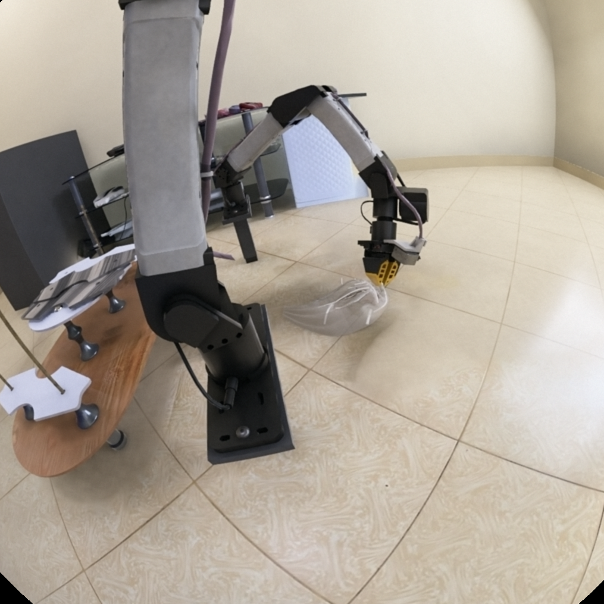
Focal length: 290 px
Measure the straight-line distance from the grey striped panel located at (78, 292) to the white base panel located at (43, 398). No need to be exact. 21 cm
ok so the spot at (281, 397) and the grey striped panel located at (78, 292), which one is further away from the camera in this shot the grey striped panel located at (78, 292)
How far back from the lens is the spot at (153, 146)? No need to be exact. 15 cm
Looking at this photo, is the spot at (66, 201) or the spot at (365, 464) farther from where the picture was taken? the spot at (66, 201)
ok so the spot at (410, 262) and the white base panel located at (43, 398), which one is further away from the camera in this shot the spot at (410, 262)
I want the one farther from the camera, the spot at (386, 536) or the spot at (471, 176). the spot at (471, 176)
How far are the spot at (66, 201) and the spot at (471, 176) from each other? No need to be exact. 225 cm
